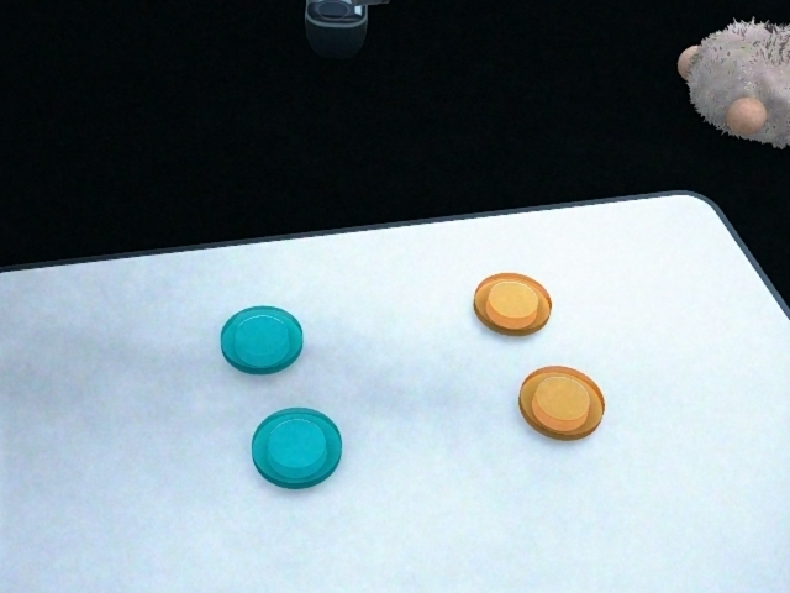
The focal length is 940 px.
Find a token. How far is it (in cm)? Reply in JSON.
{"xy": [537, 400], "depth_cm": 31.4}
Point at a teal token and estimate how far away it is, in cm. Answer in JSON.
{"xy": [257, 341], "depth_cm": 32.3}
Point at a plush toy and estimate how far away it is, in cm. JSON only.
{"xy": [720, 69], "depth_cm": 42.0}
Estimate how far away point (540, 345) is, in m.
0.339
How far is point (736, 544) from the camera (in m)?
0.289
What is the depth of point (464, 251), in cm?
36.9
